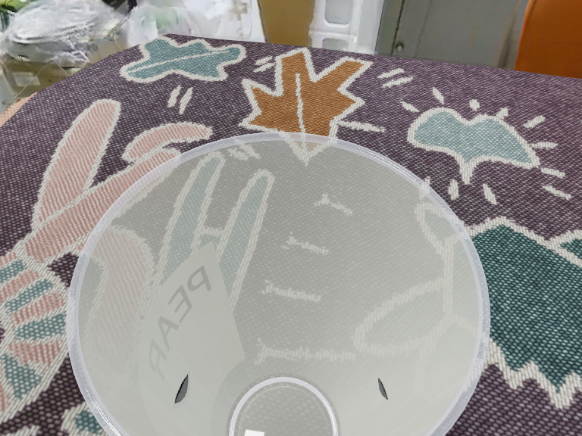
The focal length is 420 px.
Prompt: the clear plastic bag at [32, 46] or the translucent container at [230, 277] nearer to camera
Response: the translucent container

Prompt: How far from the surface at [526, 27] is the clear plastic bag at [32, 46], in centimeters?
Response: 107 centimeters

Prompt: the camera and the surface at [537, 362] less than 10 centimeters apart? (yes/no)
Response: no

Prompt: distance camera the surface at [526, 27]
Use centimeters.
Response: 54 centimeters

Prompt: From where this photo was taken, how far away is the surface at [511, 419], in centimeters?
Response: 23 centimeters

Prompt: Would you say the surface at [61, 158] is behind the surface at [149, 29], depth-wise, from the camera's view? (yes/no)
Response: no

